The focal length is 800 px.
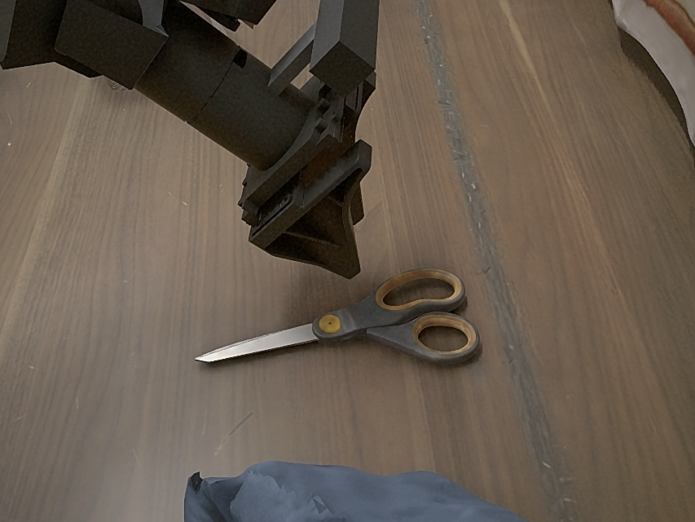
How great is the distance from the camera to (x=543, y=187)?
0.70m

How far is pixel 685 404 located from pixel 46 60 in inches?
17.84

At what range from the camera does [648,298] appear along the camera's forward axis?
1.998 feet

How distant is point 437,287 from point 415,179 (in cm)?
12.7

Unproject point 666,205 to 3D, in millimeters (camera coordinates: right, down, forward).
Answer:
(277, -48, 686)

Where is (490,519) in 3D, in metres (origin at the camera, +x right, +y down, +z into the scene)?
(0.073, 0.132, 0.406)

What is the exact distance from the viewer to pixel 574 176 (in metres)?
0.71

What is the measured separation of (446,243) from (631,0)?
36.4 cm

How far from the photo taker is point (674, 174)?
2.346 feet

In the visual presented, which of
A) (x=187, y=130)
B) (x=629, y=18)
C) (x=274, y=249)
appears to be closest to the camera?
(x=274, y=249)

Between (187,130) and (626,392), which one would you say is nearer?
(626,392)

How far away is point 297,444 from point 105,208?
0.27 metres

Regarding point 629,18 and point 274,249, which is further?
point 629,18

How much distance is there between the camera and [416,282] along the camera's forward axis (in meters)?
0.61

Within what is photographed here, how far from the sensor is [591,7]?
0.92m

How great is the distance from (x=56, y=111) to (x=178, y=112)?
32.7 cm

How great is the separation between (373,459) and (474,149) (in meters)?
0.34

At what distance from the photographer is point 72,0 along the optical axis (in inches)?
15.09

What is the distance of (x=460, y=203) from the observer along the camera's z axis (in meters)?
0.68

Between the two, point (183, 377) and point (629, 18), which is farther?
point (629, 18)

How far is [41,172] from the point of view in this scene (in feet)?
2.24

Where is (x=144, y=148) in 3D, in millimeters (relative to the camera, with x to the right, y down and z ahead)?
(-181, -100, 711)

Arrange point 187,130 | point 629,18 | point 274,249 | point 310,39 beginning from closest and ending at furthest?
point 310,39
point 274,249
point 187,130
point 629,18
